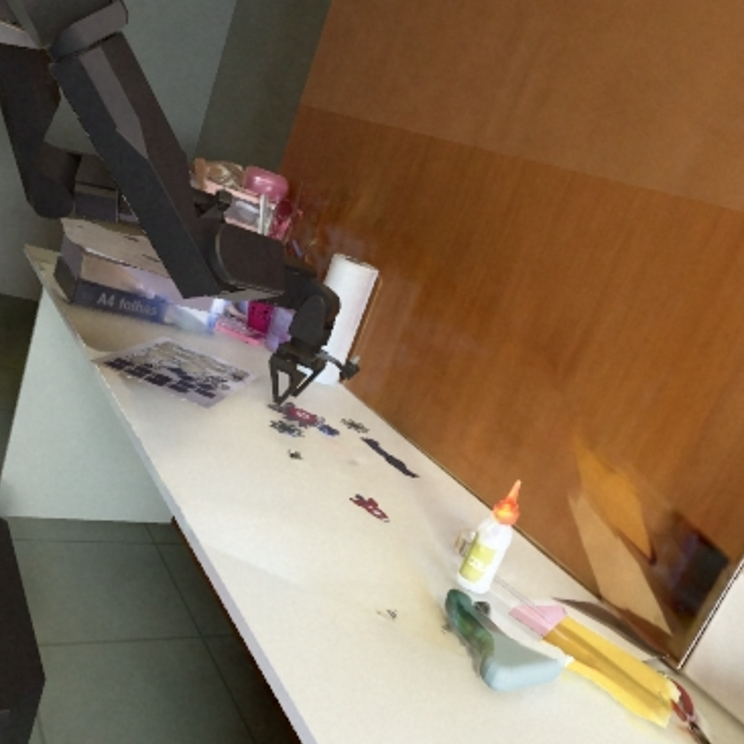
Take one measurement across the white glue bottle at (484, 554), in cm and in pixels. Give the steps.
Physical span ≈ 9.4 cm
Opposite edges: (468, 591), (498, 524)
Span in pixels = √((498 - 468)² + (591 - 524)²) = 73 px
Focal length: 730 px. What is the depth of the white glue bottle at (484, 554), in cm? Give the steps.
Distance = focal length × physical span / span in pixels = 730 × 9.4 / 73 = 94.0 cm
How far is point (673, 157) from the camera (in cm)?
102.1
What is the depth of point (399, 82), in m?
1.574
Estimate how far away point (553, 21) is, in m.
1.232
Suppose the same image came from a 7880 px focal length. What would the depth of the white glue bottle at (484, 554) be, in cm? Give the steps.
Distance = focal length × physical span / span in pixels = 7880 × 9.4 / 73 = 1014.7 cm
